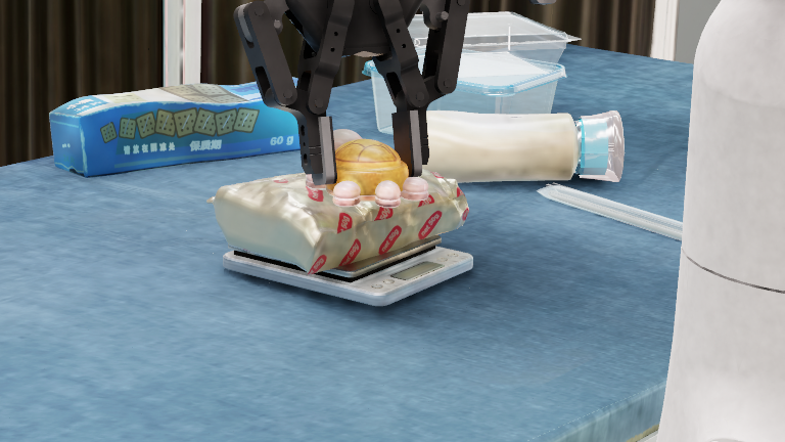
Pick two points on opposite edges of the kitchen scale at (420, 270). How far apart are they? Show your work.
Actual size ≈ 13.2 cm
Edges: (260, 277), (472, 267)
Size in the image = √((472 − 260)² + (277 − 267)²) = 212 px
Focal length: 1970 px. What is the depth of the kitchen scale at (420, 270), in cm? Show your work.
Depth = focal length × actual size / size in the image = 1970 × 13.2 / 212 = 122.7 cm
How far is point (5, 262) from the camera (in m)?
1.225
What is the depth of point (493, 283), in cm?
121.1
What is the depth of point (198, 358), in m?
1.069
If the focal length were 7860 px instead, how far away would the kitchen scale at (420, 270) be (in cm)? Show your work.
Depth = focal length × actual size / size in the image = 7860 × 13.2 / 212 = 489.4 cm
